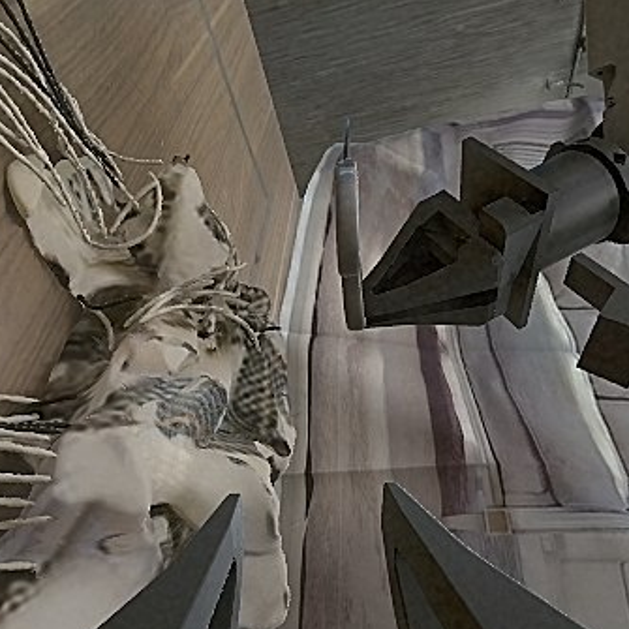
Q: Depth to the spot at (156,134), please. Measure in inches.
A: 16.6 inches
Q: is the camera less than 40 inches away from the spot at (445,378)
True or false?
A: true
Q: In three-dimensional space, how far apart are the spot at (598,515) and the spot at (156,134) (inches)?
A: 22.9 inches
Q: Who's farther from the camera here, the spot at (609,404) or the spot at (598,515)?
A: the spot at (609,404)
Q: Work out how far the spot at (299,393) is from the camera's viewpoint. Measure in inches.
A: 25.3 inches
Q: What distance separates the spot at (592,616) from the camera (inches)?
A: 15.9 inches
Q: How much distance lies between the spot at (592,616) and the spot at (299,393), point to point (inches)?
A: 16.2 inches
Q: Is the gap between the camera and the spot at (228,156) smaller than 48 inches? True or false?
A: true
